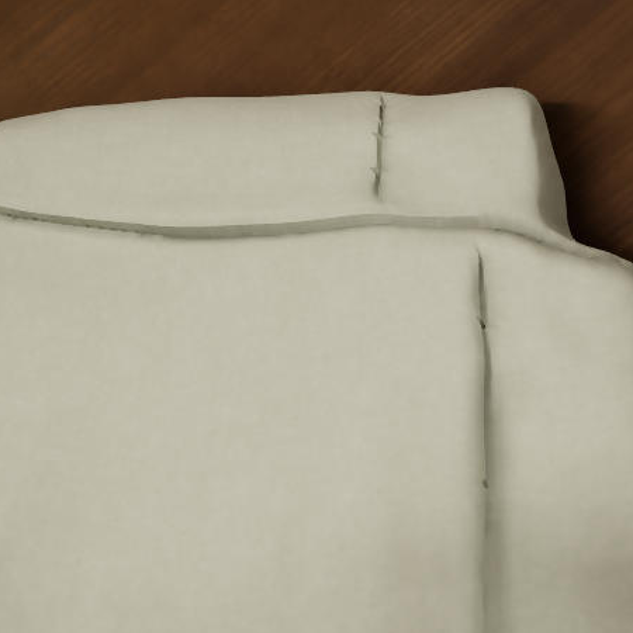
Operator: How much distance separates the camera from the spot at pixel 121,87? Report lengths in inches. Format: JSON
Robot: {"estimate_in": 10.4}
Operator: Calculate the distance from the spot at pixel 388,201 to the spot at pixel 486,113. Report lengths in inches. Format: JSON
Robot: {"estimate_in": 1.1}
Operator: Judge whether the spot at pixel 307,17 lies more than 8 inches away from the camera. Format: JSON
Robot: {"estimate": true}
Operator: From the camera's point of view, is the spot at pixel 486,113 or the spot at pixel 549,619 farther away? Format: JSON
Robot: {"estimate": "spot at pixel 486,113"}
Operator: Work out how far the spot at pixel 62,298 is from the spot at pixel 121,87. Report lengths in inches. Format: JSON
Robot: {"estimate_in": 2.8}
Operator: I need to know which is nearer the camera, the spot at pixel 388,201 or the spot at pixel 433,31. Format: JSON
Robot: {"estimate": "spot at pixel 388,201"}
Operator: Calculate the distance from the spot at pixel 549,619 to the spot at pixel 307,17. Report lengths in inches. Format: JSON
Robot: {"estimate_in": 6.0}
